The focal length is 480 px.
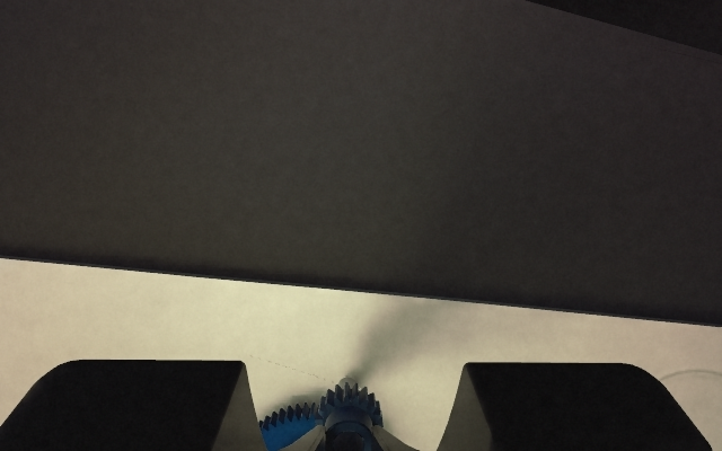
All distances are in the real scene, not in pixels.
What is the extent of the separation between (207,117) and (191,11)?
0.040 m

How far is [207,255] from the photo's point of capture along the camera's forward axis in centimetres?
19.0

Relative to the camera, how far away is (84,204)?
18.8 cm

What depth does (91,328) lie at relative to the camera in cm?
18.5

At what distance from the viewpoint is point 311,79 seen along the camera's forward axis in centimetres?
18.7

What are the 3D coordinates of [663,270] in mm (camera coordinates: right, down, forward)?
(123, 18, 196)

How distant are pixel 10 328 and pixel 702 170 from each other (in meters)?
0.277

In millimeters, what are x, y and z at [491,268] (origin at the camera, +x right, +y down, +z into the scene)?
(52, 17, 194)

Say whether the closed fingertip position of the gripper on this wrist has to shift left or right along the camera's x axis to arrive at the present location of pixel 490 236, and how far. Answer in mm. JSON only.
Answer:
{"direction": "right", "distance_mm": 56}

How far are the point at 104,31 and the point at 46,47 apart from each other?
23 millimetres

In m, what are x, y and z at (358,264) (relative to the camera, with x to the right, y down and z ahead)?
(-0.001, 0.015, 0.192)

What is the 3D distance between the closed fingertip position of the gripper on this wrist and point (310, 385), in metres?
0.040

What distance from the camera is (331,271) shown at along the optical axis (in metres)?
0.192

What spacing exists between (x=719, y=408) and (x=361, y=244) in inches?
6.21

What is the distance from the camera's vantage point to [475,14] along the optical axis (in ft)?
0.613

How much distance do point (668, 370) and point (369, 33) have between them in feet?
0.582

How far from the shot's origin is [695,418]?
193 mm

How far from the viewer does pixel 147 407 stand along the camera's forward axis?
4.3cm

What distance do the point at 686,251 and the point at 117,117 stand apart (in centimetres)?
23.1

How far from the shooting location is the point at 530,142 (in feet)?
0.626

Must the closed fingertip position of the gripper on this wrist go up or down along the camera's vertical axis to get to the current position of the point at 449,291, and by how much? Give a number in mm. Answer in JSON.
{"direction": "up", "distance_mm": 40}

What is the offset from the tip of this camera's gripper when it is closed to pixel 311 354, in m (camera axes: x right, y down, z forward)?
(-0.014, -0.016, 0.036)
